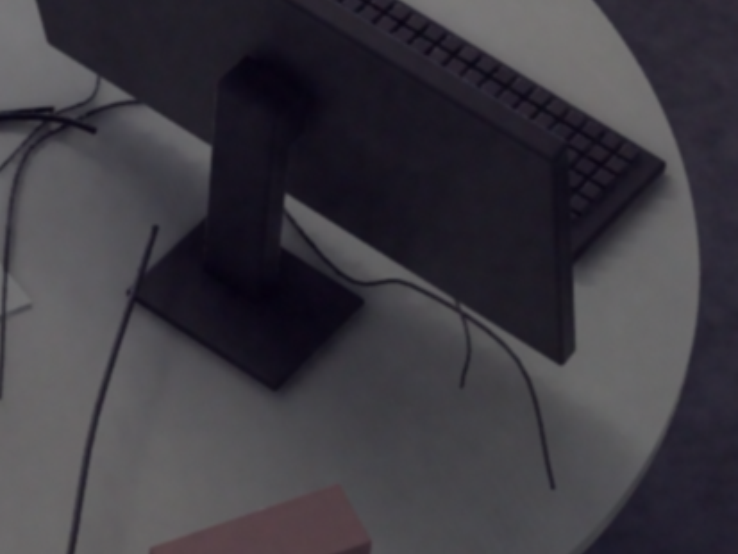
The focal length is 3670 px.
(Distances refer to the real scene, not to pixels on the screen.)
the spot at pixel (254, 149)–the spot at pixel (506, 494) distance: 0.35 meters
depth at the spot at pixel (422, 388): 3.03 meters
depth reading for the spot at pixel (395, 211): 2.98 meters
the spot at pixel (737, 404) depth: 3.99 meters
line length the spot at pixel (737, 404) to the spot at pixel (422, 388): 1.02 meters
viewer distance to the spot at pixel (254, 149): 2.92 meters
range to the spot at pixel (283, 45): 2.86 meters
the spot at pixel (427, 379) / the spot at pixel (395, 211) distance: 0.15 meters
